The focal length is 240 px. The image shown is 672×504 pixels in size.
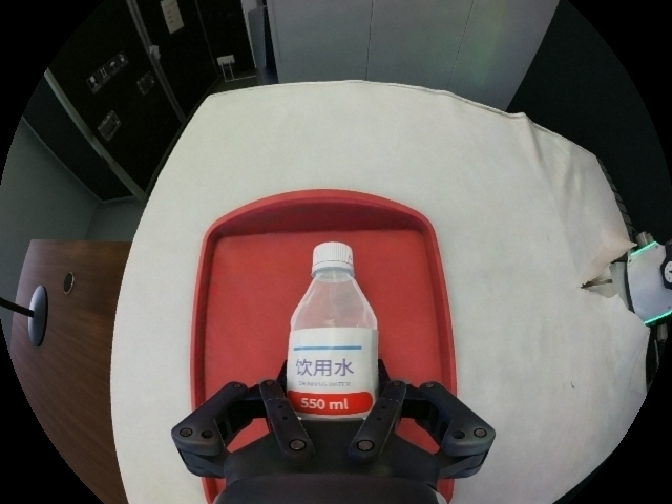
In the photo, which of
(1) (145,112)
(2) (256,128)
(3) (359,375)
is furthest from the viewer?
(1) (145,112)

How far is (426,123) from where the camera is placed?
347 millimetres

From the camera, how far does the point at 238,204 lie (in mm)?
275

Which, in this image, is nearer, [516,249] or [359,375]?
[359,375]

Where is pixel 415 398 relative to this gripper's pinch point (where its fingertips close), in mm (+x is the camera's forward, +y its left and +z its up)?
(-58, -46, 8)

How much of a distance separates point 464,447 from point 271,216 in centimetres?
24.9

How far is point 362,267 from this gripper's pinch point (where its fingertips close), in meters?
0.108

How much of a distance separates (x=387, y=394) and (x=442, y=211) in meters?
0.234

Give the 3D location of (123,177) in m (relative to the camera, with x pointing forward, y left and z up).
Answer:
(0.908, 1.209, 0.421)

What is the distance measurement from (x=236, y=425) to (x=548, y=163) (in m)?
0.635

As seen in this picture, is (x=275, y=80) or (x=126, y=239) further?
(x=126, y=239)

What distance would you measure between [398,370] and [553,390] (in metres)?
0.240

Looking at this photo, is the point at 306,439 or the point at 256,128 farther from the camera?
the point at 256,128

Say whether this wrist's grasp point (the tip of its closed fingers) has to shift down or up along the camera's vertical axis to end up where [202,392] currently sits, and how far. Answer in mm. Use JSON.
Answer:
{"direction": "down", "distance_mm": 50}

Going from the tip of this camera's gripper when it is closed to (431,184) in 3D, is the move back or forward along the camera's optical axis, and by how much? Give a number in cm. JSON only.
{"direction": "forward", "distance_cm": 12.3}

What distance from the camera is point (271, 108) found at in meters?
0.359

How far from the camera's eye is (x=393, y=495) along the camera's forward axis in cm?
3.2

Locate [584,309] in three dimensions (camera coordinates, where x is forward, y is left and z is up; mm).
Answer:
(215, -392, -90)

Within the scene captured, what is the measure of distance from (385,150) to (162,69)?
70.78 inches

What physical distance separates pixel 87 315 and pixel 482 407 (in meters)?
0.587

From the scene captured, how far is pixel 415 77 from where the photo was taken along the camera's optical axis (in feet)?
2.726

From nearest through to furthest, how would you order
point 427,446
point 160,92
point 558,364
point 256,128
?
point 427,446, point 558,364, point 256,128, point 160,92

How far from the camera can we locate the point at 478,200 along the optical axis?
0.930 feet

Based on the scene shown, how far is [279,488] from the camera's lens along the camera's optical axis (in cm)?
3.3

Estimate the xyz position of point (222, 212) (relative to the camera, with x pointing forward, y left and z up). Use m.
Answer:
(0.271, 0.143, 0.050)

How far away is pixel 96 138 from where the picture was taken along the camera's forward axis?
0.637 meters

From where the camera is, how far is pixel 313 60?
78.3 centimetres
